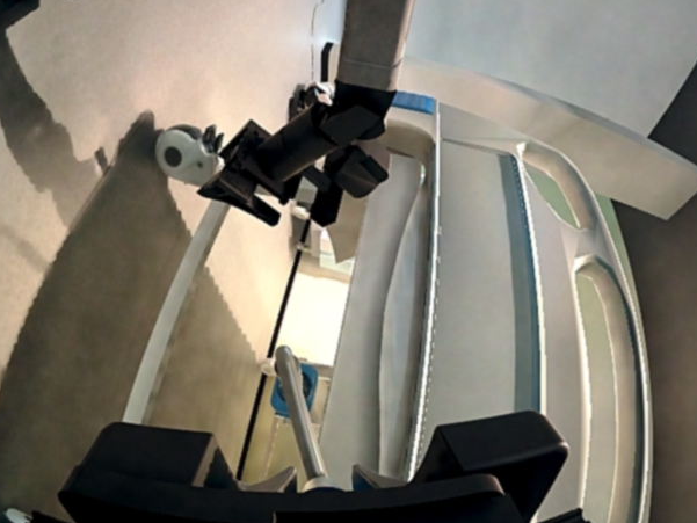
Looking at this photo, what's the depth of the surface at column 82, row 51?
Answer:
35.9 cm
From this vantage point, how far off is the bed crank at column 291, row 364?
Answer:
20.7 cm
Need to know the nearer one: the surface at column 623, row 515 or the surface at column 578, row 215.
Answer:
the surface at column 623, row 515
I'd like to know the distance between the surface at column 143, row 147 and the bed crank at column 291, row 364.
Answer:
61.1 cm
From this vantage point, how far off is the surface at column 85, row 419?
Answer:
51.4 cm
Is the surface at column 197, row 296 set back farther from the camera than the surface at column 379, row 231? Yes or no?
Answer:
yes
